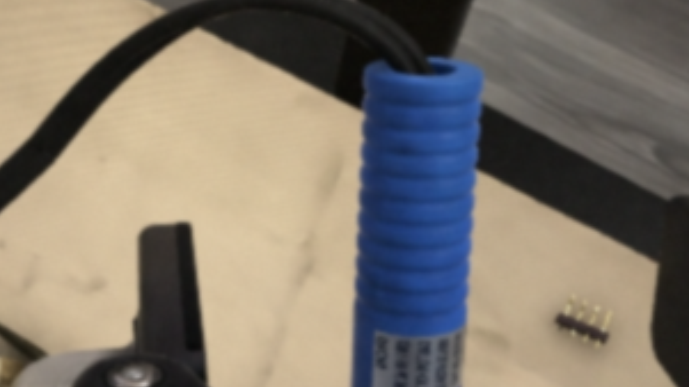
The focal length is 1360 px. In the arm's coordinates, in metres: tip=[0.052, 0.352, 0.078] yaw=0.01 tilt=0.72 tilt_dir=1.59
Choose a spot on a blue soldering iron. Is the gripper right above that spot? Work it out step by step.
Blue soldering iron: at (392, 257)
Going straight down, the gripper lands at: (387, 318)
Offset right in the image ≈ 0.000 m
Offset up in the image ≈ 0.007 m
Image right, in the arm's axes = (cos(yaw), sin(yaw)) = (cos(0.01), sin(0.01)) = (1.000, 0.010)
Image up, in the arm's axes = (-sin(yaw), cos(yaw)) = (-0.010, 1.000)
Move = offset right × image right + offset up × image up = 0.000 × (1.000, 0.010) + 0.007 × (-0.010, 1.000) = (0.000, 0.007) m
Goal = tip + move = (0.052, 0.352) + (0.000, 0.007) = (0.052, 0.359) m
Length of the move = √(0.000² + 0.007²) = 0.007 m
Lined up (within 0.02 m)? 0.007 < 0.02, so yes
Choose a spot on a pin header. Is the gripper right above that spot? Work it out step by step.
Pin header: at (561, 319)
Going straight down, the gripper lands at: (387, 318)
Offset right in the image ≈ 0.070 m
Offset up in the image ≈ 0.035 m
Image right, in the arm's axes = (cos(yaw), sin(yaw)) = (cos(0.01), sin(0.01)) = (1.000, 0.010)
Image up, in the arm's axes = (-sin(yaw), cos(yaw)) = (-0.010, 1.000)
Move = offset right × image right + offset up × image up = 0.070 × (1.000, 0.010) + 0.035 × (-0.010, 1.000) = (0.070, 0.036) m
Goal = tip + move = (0.052, 0.352) + (0.070, 0.036) = (0.122, 0.388) m
Length of the move = √(0.070² + 0.036²) = 0.079 m
Lined up (within 0.02 m)? 0.079 ≥ 0.02, so no
